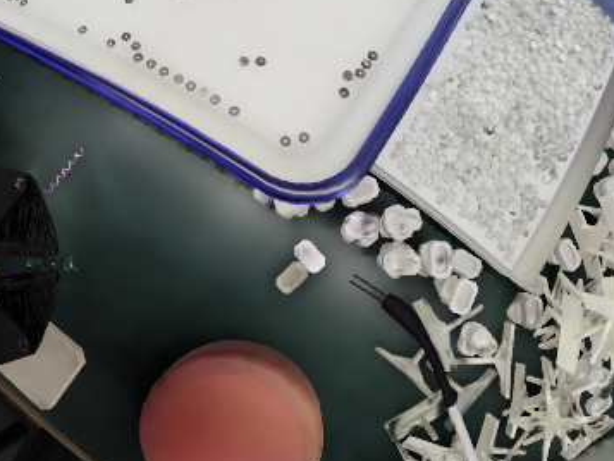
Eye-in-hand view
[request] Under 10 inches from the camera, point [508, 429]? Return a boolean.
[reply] True
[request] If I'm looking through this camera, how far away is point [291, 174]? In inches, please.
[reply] Approx. 7.3 inches
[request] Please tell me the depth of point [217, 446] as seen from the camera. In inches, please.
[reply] Approx. 6.8 inches
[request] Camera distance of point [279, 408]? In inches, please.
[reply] Approx. 6.8 inches
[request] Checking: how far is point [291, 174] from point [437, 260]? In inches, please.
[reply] Approx. 2.7 inches
